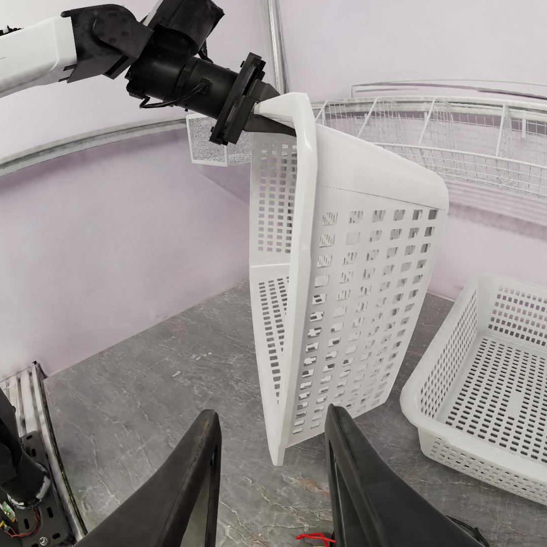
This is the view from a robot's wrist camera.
What is the true 3D distance from point (306, 241) to the white mesh hanging basket @ (227, 158)?
17.6 inches
Give the depth of the white plastic basket @ (320, 225) relative to the camera.
5.5 inches
The white mesh hanging basket @ (227, 158) — depth?
20.6 inches
From the camera, how far is point (306, 241)?
5.0 inches
Would point (326, 525) be farther from the viewpoint than point (352, 230)?
Yes
Is the separation between point (383, 295) and the camera under 10 inches?
Yes
what is distance of point (519, 508) to the camera
8.2 inches
Point (310, 228) and point (27, 508): which of them is farther from the lens?
Point (27, 508)
